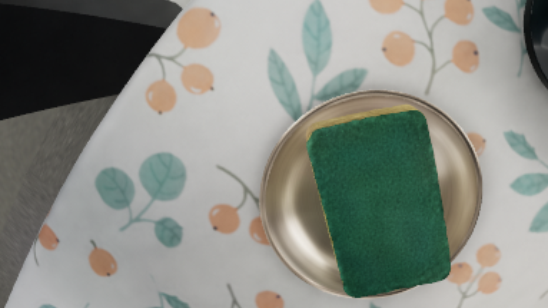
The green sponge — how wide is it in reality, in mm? 66mm
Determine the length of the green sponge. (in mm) 108mm
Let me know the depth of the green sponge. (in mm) 238mm
